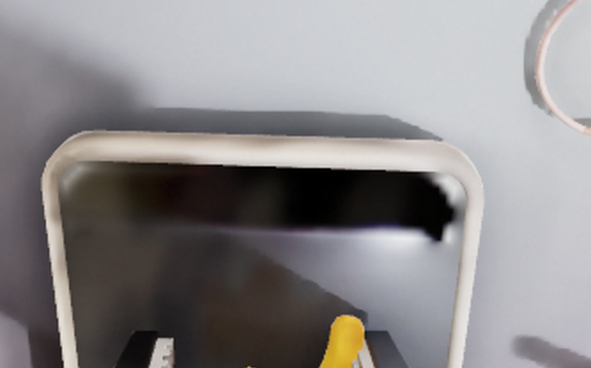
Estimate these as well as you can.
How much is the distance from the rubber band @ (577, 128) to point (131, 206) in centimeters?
8.3
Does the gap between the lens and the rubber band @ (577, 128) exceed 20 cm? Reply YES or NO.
NO.
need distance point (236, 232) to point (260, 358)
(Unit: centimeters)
2.9
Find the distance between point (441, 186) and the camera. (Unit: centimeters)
13.4
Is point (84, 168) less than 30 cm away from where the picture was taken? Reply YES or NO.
YES.
